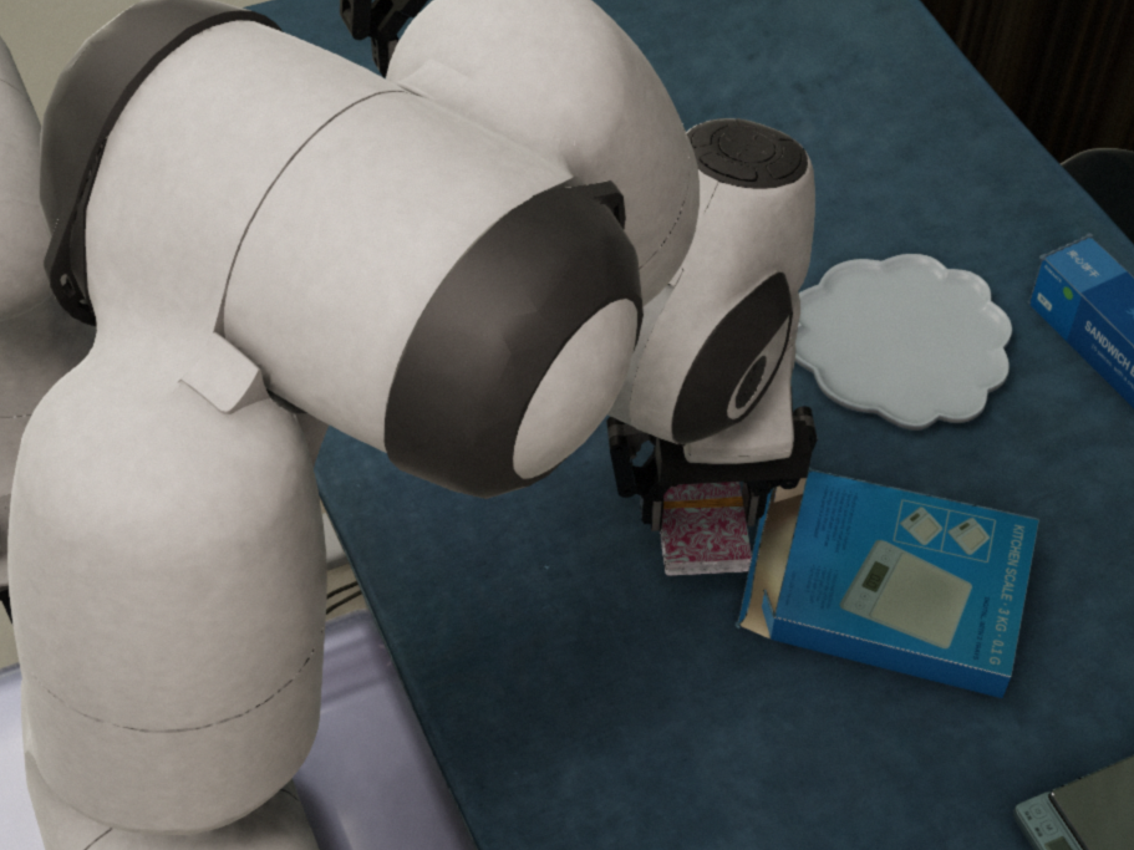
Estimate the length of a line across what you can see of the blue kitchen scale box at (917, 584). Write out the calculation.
Real span ≈ 19.7 cm
Edge pixels: (753, 546), (1023, 609)
Span in pixels = sqrt((1023 - 753)^2 + (609 - 546)^2) = 277 px
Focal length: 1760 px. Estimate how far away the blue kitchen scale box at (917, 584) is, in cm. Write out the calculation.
Depth = focal length * real span / span in pixels = 1760 * 19.7 / 277 = 125.2 cm
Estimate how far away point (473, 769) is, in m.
1.176
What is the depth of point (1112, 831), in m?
1.137
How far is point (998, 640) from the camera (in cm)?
121.2
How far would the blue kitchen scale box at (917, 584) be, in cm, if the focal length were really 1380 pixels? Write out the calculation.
Depth = focal length * real span / span in pixels = 1380 * 19.7 / 277 = 98.1 cm
